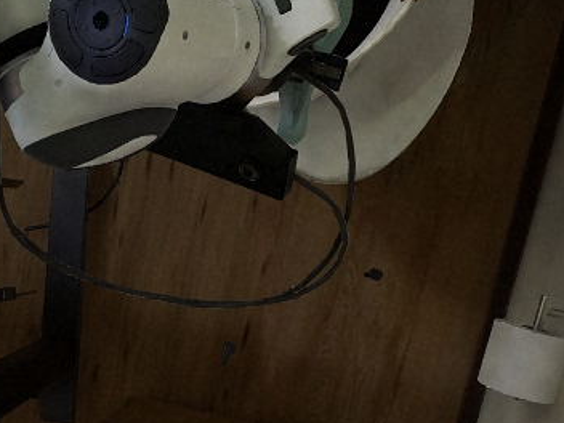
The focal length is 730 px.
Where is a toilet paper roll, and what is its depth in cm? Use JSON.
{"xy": [507, 362], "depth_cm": 110.7}
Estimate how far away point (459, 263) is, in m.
1.61
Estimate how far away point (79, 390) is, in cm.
171.4
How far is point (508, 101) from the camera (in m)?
1.56
